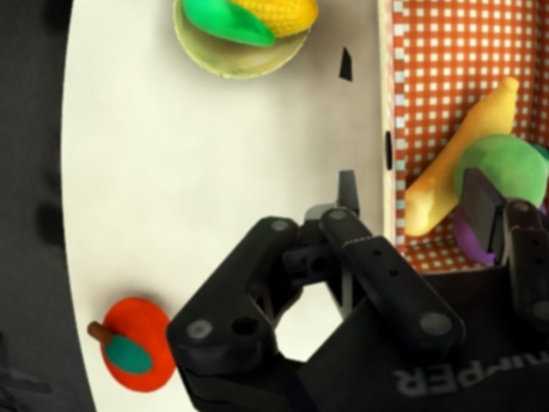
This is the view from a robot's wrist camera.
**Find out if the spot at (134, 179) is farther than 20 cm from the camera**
yes

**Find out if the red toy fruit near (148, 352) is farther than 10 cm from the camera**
yes

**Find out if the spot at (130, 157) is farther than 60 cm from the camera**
no

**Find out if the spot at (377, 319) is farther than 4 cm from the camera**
yes

